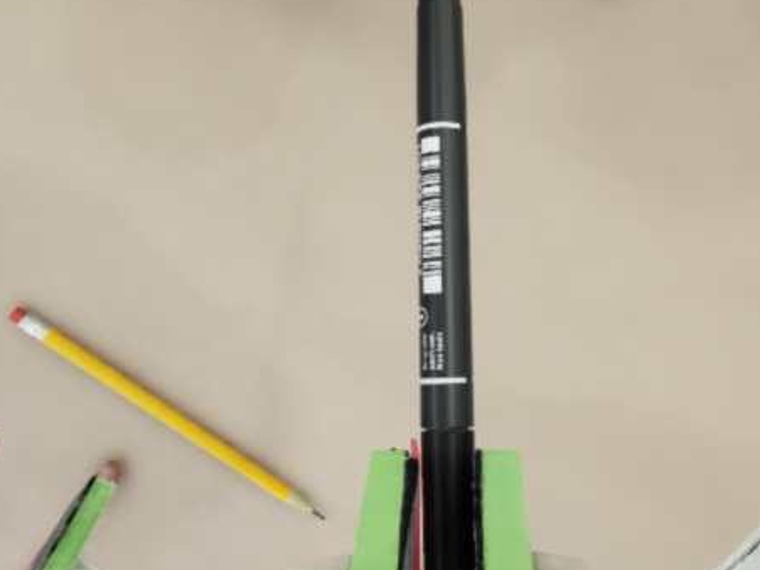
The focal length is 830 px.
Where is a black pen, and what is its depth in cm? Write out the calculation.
Pixel: (444, 64)
Edge pixels: (418, 201), (468, 200)
Span in the image = √((468 − 418)² + (201 − 200)²) = 50 px
Physical span ≈ 1.0 cm
Depth = focal length × physical span ÷ span in the image = 830 × 1.0 ÷ 50 = 16.6 cm
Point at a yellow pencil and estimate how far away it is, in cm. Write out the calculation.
Pixel: (192, 434)
Edge pixels: (12, 312), (325, 520)
Span in the image = √((325 − 12)² + (520 − 312)²) = 376 px
Physical span ≈ 18.3 cm
Depth = focal length × physical span ÷ span in the image = 830 × 18.3 ÷ 376 = 40.4 cm
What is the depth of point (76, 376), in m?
0.39
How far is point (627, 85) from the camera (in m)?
0.31
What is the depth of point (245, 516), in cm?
44.1
